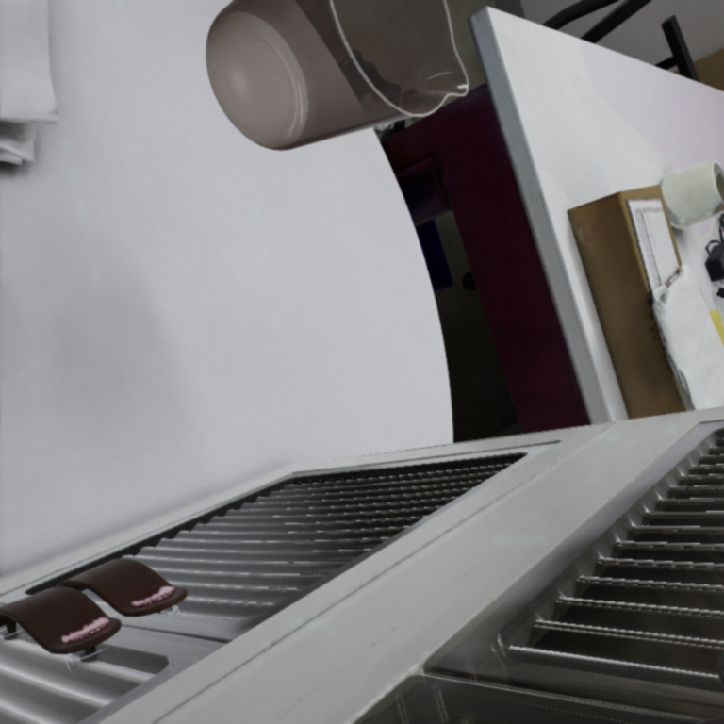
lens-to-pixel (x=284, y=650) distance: 155 millimeters
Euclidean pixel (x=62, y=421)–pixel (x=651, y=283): 793 millimeters
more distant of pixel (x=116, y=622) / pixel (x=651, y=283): Pixel (x=651, y=283)
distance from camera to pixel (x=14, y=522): 369 millimeters
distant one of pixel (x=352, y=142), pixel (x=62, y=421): Pixel (x=352, y=142)
